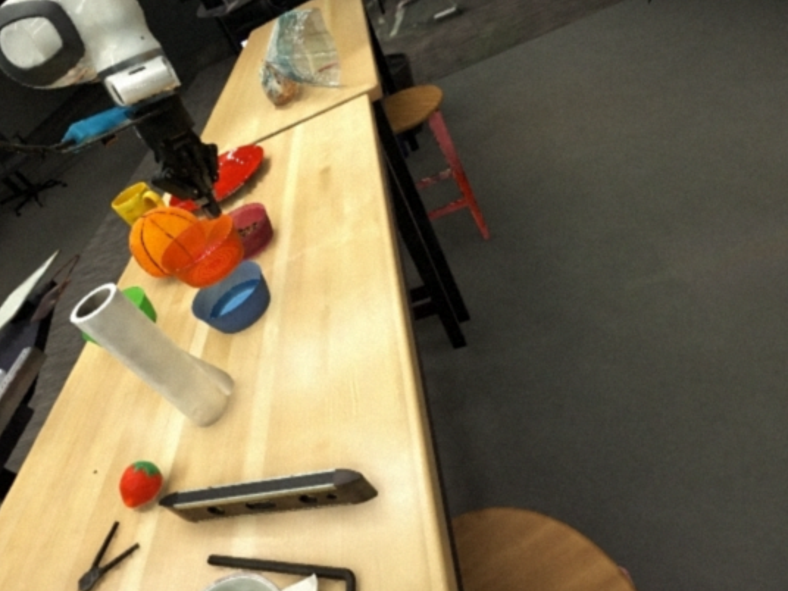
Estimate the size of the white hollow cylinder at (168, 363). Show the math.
True size ≈ 20.9 cm
Opposite edges: (86, 295), (226, 411)
Apparent size = √((226 - 86)² + (411 - 295)²) = 182 px
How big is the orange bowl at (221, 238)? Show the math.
True size ≈ 10.4 cm
Opposite edges: (179, 279), (233, 225)
Apparent size = √((233 - 179)² + (279 - 225)²) = 76 px
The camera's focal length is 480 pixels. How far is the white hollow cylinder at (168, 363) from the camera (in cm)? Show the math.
Depth = focal length × true size / apparent size = 480 × 20.9 / 182 = 55.1 cm
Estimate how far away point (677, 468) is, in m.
1.212
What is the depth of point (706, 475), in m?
1.177
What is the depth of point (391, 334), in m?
0.572
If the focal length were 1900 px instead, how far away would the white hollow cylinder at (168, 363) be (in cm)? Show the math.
Depth = focal length × true size / apparent size = 1900 × 20.9 / 182 = 218.2 cm
